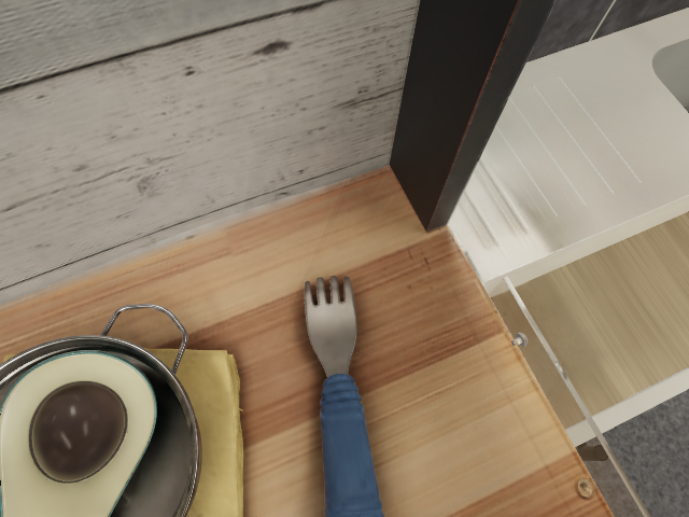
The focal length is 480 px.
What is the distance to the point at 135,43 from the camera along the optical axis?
0.15m

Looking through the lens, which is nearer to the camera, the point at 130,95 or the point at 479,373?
the point at 130,95

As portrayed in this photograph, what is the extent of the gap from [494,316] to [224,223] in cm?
15.0

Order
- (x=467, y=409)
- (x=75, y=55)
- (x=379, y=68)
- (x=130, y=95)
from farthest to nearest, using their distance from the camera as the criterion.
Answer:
1. (x=467, y=409)
2. (x=379, y=68)
3. (x=130, y=95)
4. (x=75, y=55)

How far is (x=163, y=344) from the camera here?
0.767 feet

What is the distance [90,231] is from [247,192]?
2.95 inches

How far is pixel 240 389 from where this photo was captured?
0.23 metres

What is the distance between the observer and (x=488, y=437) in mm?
221

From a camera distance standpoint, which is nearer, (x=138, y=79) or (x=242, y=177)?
(x=138, y=79)

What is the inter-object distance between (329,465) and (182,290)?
11.3 centimetres

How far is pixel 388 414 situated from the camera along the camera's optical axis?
224 millimetres

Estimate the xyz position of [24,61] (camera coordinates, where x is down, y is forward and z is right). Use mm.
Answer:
(-58, 140, -94)

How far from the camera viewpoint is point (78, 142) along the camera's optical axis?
17.5 cm

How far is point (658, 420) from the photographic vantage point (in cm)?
80.3

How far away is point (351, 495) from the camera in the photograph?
0.641 feet

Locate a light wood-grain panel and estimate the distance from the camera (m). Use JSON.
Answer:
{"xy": [661, 394], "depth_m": 0.346}

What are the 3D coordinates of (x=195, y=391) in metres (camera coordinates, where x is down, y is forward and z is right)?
(0.060, 0.217, -0.068)

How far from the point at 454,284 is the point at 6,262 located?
211 mm
